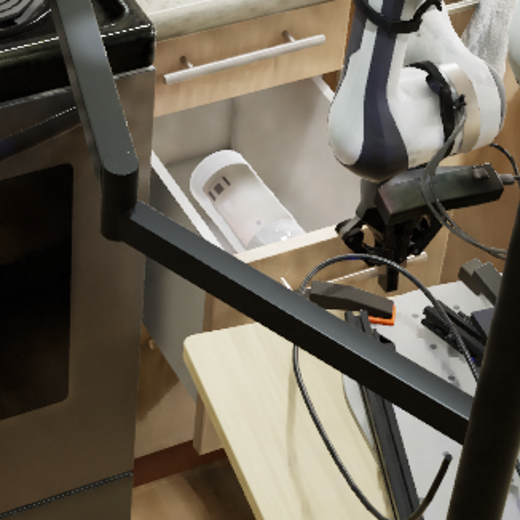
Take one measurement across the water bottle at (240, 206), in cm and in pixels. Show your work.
Real size ≈ 7.9 cm
Opposite edges: (216, 226), (266, 187)
Apparent size = √((266 − 216)² + (226 − 187)²) = 63 px
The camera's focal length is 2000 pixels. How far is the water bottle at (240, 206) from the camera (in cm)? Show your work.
Depth = focal length × real size / apparent size = 2000 × 7.9 / 63 = 250.8 cm
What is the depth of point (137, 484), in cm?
279.0
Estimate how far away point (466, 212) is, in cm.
270.5
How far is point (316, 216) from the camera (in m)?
2.512
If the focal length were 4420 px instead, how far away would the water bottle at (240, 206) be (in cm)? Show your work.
Depth = focal length × real size / apparent size = 4420 × 7.9 / 63 = 554.3 cm
